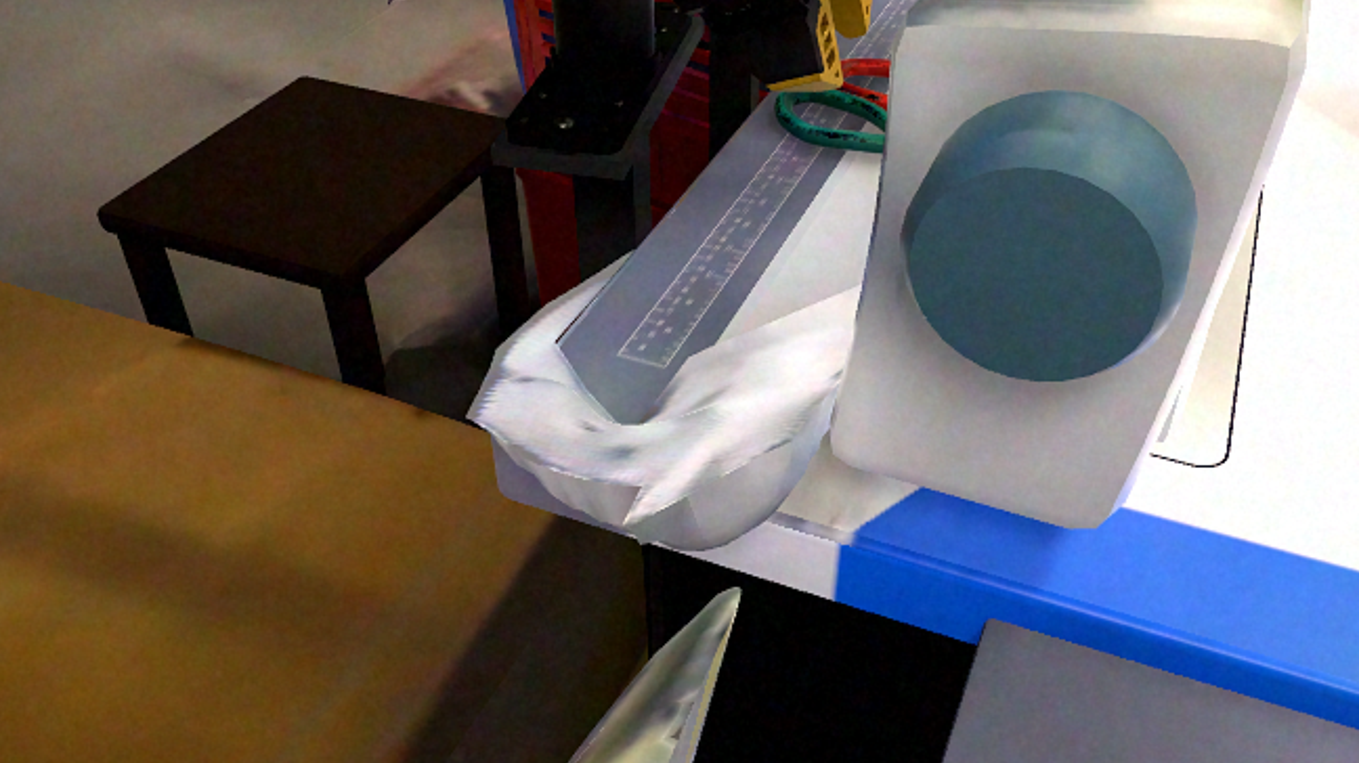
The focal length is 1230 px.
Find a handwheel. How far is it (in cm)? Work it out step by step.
Location: (1076, 288)
Opposite edges: (987, 368), (1119, 104)
Size in the image = √((1119 − 987)² + (368 − 104)²) = 295 px
Actual size ≈ 7.8 cm
Depth = focal length × actual size / size in the image = 1230 × 7.8 / 295 = 32.5 cm
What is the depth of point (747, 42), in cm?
63.9
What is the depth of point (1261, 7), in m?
0.320
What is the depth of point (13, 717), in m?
0.673
